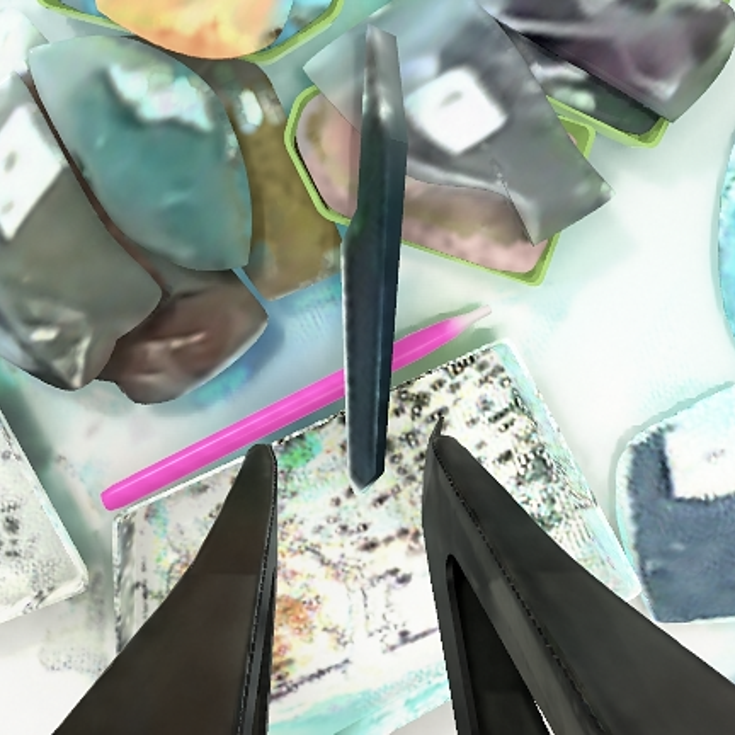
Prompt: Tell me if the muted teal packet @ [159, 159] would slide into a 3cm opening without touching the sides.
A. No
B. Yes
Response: A. No

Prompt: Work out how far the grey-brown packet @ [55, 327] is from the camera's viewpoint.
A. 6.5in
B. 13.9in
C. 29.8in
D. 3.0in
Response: A. 6.5in

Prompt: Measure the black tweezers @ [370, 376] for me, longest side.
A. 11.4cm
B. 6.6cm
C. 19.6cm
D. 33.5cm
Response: A. 11.4cm

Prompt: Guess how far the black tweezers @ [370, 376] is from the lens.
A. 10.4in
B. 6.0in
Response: B. 6.0in

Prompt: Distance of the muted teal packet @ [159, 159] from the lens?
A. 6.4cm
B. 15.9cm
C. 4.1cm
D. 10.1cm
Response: B. 15.9cm

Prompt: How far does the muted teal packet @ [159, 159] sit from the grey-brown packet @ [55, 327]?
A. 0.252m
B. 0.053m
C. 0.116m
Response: B. 0.053m

